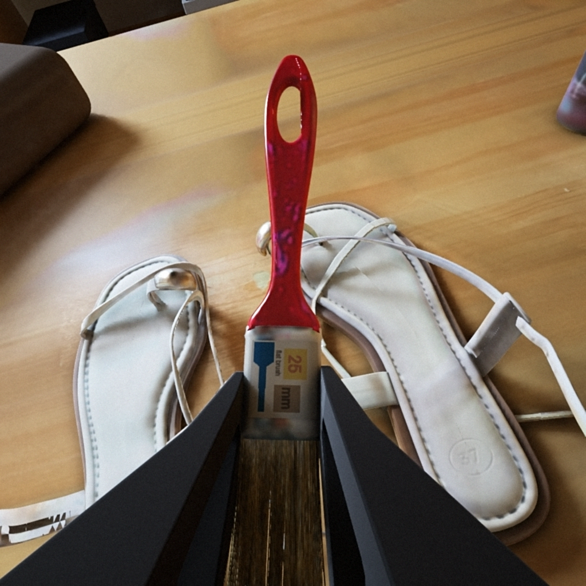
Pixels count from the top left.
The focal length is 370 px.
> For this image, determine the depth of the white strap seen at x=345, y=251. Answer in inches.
11 in
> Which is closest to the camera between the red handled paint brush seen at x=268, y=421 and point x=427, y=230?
the red handled paint brush seen at x=268, y=421
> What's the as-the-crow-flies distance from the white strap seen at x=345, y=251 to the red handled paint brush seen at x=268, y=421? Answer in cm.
18 cm
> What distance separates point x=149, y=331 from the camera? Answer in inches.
11 in
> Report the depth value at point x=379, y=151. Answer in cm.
36 cm
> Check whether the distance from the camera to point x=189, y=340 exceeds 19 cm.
yes
